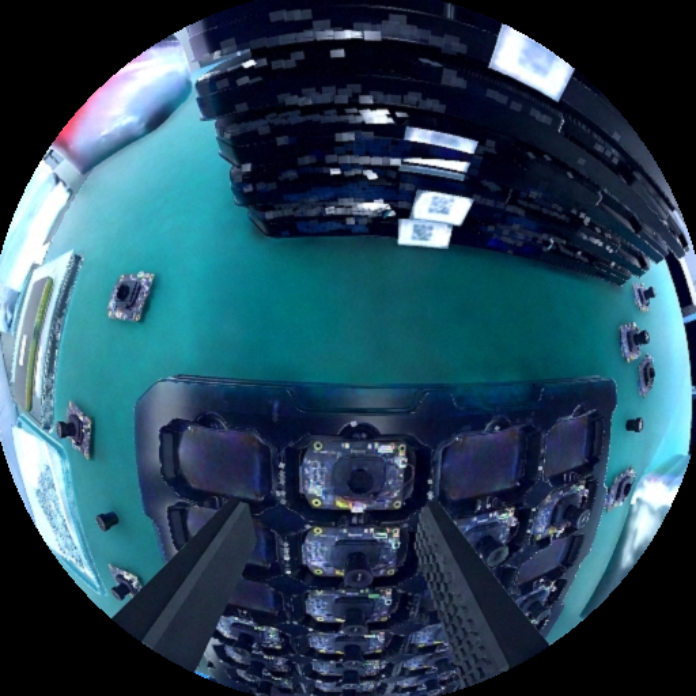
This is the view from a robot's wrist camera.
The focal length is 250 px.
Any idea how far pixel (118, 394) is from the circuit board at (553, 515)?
334 mm.
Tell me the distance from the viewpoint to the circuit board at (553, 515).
103 mm.
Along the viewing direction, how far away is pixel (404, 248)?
152 mm.
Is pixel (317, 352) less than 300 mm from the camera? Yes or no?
Yes.
